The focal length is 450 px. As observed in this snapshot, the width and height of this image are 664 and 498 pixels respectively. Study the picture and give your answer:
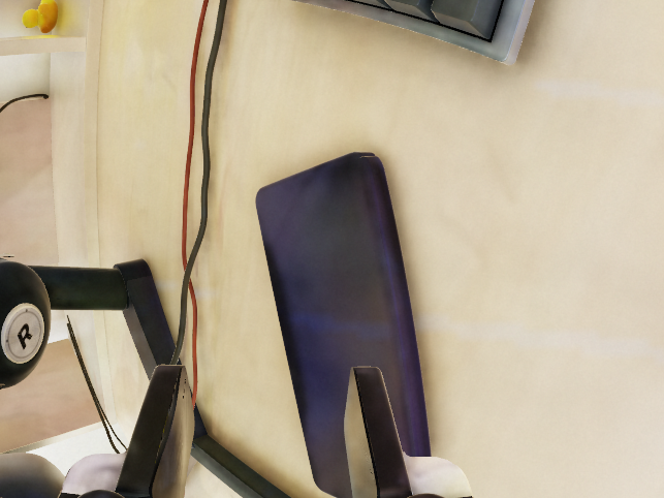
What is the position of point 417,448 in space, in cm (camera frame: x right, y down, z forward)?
(3.9, 8.6, 18.1)

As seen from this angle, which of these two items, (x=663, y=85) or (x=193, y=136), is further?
(x=193, y=136)

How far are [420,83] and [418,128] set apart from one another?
0.059 feet

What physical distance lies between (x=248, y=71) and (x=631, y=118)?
0.649 ft

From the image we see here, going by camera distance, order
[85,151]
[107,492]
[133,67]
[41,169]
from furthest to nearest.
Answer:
[41,169] → [85,151] → [133,67] → [107,492]

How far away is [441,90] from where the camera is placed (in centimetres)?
16.0

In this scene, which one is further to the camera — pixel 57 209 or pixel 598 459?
pixel 57 209

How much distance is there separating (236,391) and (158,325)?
4.55 inches

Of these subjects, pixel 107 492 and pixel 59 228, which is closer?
pixel 107 492

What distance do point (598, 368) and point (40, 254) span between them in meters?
0.824

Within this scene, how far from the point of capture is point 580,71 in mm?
121

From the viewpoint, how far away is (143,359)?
0.396 metres

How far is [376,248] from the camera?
0.179m

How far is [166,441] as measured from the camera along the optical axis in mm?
73

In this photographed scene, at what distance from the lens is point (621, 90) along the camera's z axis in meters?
0.113

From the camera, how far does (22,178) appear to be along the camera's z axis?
0.608 meters

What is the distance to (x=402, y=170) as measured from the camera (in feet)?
0.591

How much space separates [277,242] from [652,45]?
0.186 m

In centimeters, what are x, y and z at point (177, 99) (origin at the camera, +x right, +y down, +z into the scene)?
(-11.3, -11.2, 30.7)

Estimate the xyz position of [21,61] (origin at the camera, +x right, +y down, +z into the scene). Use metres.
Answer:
(-0.495, -0.318, 0.563)

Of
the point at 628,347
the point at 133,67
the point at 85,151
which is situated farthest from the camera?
the point at 85,151

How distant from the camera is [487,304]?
0.162 m

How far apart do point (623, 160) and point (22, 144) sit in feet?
2.498
